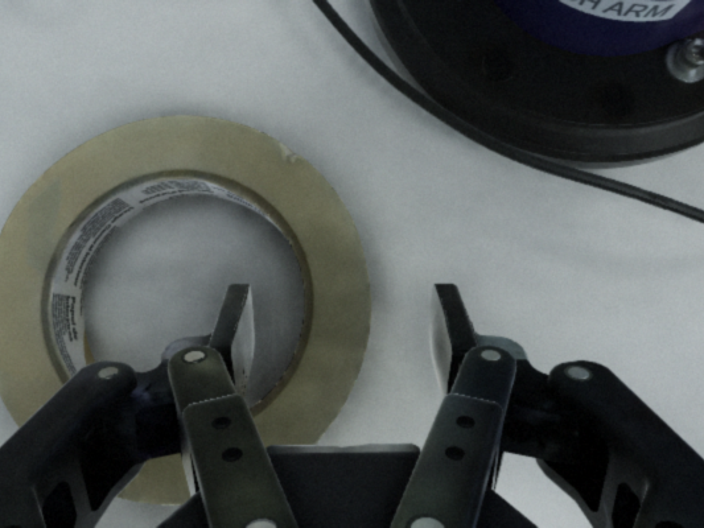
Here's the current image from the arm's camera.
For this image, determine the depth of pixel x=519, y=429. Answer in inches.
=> 5.6in.
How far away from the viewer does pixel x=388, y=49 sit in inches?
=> 8.5in.
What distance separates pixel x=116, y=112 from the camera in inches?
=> 8.6in.
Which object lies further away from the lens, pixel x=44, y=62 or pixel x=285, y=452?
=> Pixel x=44, y=62.
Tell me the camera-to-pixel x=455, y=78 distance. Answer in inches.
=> 8.1in.
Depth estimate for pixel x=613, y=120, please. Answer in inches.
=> 7.9in.
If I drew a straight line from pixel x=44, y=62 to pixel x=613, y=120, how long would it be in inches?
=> 7.7in.
